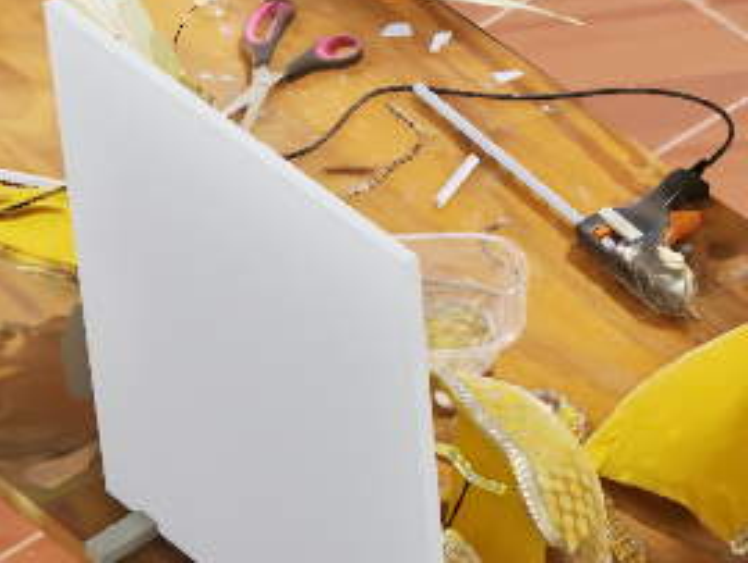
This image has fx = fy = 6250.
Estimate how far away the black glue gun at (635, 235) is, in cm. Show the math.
Actual size ~ 7.2 cm
Endpoints: (573, 231), (678, 238)
Apparent size = sqrt((678 - 573)**2 + (238 - 231)**2) = 105 px
Distance = focal length * actual size / apparent size = 6250 * 7.2 / 105 = 428.6 cm
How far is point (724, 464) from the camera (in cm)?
410.8
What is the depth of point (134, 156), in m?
3.914
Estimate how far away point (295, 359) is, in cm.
386.6
